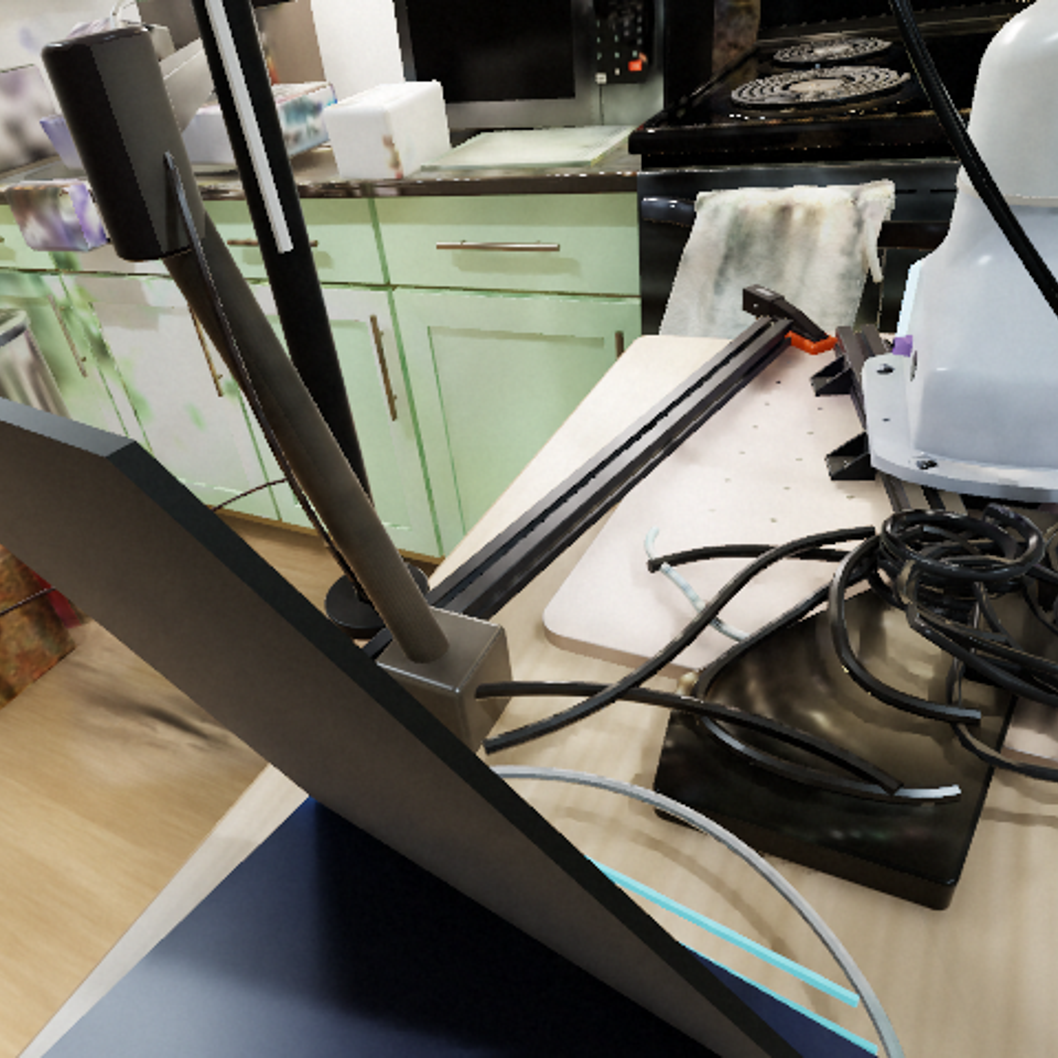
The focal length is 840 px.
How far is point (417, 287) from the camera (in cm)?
138.2
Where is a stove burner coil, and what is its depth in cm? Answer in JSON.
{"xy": [823, 91], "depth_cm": 96.4}
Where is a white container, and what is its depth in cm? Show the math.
Pixel: (358, 133)
Endpoints: (331, 140), (447, 122)
Size in the image = √((447 − 331)² + (140 − 122)²) = 117 px
True size ≈ 18.4 cm
Depth = focal length × true size ÷ size in the image = 840 × 18.4 ÷ 117 = 132.1 cm
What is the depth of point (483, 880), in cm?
25.3
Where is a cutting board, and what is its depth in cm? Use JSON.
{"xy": [567, 153], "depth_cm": 116.6}
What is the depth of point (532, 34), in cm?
125.0
